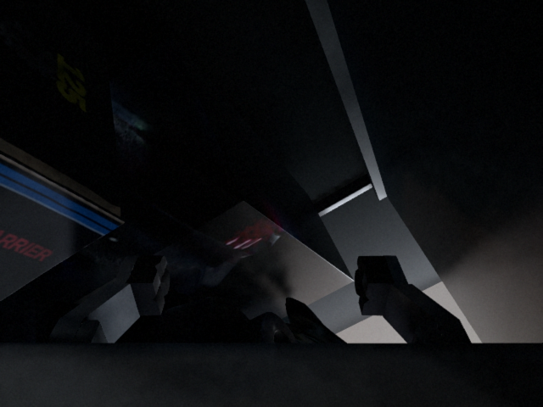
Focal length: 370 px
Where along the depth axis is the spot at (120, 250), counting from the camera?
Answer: The photo places the spot at (120, 250) at a depth of 25.6 cm.
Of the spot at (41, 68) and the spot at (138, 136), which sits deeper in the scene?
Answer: Comparing the spot at (41, 68) with the spot at (138, 136), the object at greater depth is the spot at (138, 136).
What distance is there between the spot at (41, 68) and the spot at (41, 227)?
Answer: A straight line from the spot at (41, 68) to the spot at (41, 227) would be 7.2 cm long.
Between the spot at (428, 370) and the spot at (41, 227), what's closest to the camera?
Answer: In the depth comparison of the spot at (428, 370) and the spot at (41, 227), the closer one is the spot at (428, 370).
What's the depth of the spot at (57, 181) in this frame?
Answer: From the viewpoint of this photo, the spot at (57, 181) is 13.4 cm away.
